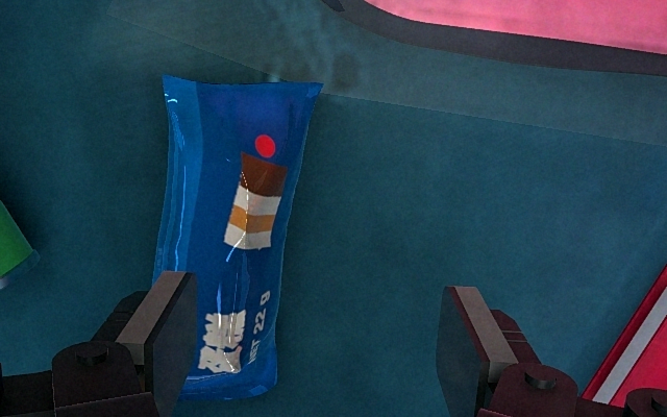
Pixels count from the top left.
From the jaws, how far left or right is the blue packet located at (247, 213)?
1. left by 2.1 cm 2. right by 2.1 cm
-> 1
From the jaws, how far left or right is the surface at (117, 203)?
1. left by 7.4 cm 2. right by 7.4 cm
-> 1
From the jaws, how far left or right is the surface at (270, 86)?
-> left by 1.6 cm
From the jaws, how far left or right is the surface at (559, 180)?
1. left by 8.4 cm 2. right by 8.4 cm
-> 2
In the direction the gripper is pointing, how far off is the blue packet located at (247, 213)?
1. 6.4 cm 2. 4.4 cm 3. 3.0 cm 4. 2.0 cm
-> 2
in my own camera frame should I move up or down so I'm pointing straight at the blue packet located at (247, 213)
1. down 2. up
-> 2
